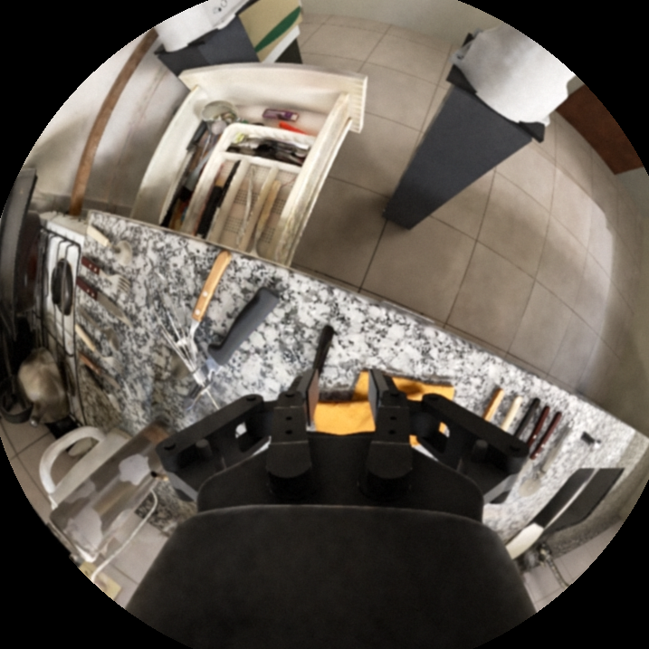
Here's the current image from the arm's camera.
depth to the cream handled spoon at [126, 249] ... 0.263 m
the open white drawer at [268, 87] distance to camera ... 0.285 m
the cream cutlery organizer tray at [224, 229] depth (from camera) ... 0.400 m
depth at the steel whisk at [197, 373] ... 0.258 m
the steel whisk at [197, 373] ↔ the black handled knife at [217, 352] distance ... 0.040 m
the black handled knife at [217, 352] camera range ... 0.256 m
